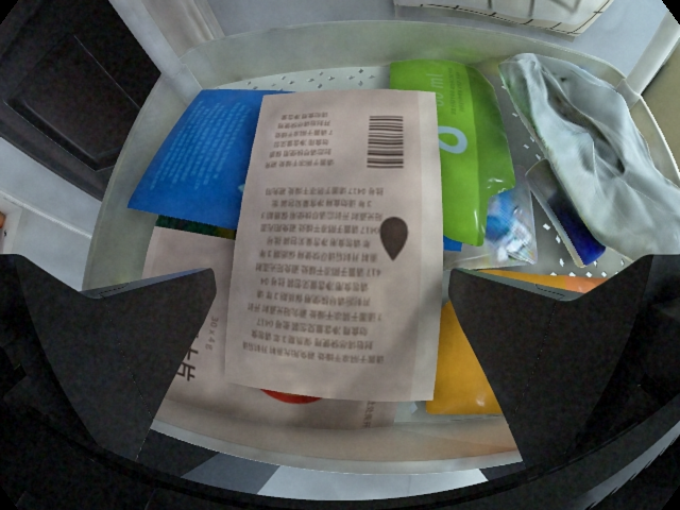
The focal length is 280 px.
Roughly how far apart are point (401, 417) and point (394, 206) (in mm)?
91

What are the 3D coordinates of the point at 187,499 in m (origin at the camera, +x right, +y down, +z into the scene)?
(-0.010, 0.016, 0.012)

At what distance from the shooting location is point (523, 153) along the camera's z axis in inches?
5.50

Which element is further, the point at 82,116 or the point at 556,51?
the point at 82,116

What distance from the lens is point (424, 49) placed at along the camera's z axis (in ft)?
0.48

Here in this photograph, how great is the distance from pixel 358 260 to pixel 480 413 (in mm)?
88

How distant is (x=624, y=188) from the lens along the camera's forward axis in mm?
89

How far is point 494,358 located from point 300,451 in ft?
0.22

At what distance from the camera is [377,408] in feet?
0.35

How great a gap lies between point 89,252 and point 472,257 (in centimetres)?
19.2

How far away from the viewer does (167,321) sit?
0.07m

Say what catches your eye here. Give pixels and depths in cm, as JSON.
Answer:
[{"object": "dark blue tube", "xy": [573, 231], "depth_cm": 10.6}, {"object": "grey bag", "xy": [612, 142], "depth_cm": 9.6}, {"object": "pale pink packet", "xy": [351, 256], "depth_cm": 10.1}]

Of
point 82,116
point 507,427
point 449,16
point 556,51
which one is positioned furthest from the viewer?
point 82,116

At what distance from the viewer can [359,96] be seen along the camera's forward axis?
0.396 ft

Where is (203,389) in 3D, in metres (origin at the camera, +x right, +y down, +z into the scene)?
(-0.060, 0.059, 0.105)

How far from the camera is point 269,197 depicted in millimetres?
112

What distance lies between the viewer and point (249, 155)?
134mm

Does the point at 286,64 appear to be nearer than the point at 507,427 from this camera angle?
No
